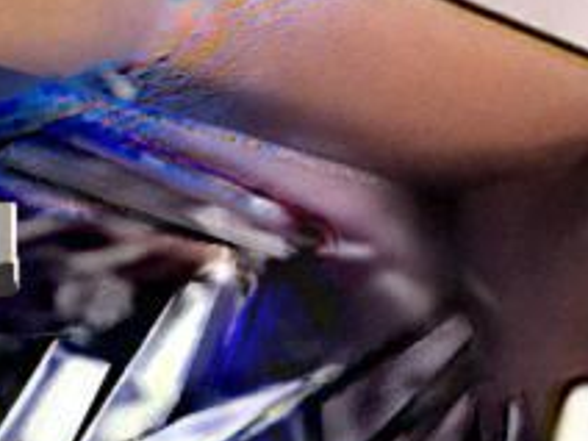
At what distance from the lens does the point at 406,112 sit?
0.60m

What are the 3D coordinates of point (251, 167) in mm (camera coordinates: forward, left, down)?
(638, 16, -20)

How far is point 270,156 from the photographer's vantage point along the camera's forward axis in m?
0.64

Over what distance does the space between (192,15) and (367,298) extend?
14.2 cm

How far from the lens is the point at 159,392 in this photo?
0.58 metres

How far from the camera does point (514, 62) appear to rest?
559 millimetres

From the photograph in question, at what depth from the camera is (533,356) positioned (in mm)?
634

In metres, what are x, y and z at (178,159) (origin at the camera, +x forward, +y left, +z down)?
(0.627, 0.042, -0.023)

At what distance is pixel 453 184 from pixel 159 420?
0.510 feet

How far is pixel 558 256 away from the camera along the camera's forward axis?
24.59 inches

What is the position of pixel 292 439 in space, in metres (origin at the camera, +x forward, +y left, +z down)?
(0.621, 0.000, 0.080)

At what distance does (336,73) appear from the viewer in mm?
586

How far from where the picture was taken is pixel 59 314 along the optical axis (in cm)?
59.0

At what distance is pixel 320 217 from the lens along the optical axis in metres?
0.65

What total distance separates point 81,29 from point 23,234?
7.4 centimetres

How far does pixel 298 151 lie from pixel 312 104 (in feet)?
0.13

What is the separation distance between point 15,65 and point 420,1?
0.513ft
